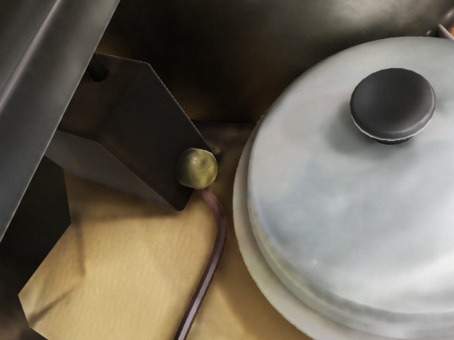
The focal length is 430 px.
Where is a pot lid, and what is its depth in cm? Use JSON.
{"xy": [412, 199], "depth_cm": 18.1}
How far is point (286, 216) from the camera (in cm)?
19.6
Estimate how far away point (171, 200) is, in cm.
26.6
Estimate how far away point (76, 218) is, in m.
0.30
